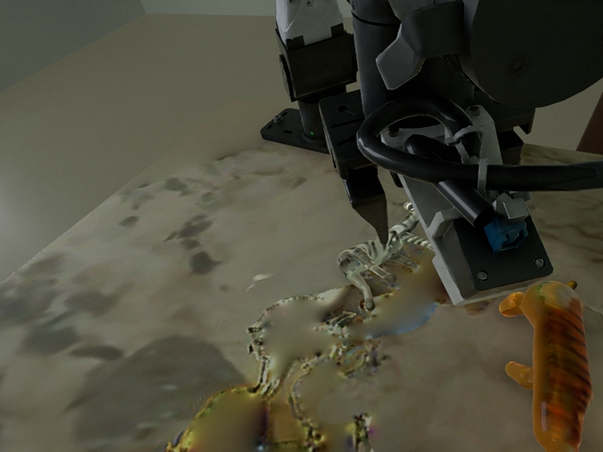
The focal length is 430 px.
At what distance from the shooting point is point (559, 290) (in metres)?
0.29

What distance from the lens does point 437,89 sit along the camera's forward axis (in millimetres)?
195

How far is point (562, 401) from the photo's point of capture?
0.24 metres

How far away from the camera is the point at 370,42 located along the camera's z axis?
189mm

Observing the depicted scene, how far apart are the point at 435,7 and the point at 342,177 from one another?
120 mm

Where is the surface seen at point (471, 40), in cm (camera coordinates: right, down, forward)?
(4.2, -4.6, 10.5)

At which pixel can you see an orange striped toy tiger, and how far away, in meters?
(558,314), 0.277 meters

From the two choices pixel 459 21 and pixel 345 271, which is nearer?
pixel 459 21

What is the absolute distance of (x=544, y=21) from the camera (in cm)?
10.6

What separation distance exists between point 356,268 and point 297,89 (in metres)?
0.21

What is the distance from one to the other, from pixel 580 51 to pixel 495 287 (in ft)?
0.27

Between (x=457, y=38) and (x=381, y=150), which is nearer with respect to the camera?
(x=457, y=38)

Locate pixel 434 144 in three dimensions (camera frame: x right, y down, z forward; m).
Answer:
(0.056, -0.034, 0.180)

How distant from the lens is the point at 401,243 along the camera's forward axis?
39.7 centimetres

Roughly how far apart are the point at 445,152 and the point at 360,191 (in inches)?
2.64

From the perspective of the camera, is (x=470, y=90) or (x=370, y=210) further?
(x=370, y=210)

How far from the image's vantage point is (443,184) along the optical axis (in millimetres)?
161

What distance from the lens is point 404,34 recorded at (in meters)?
0.11
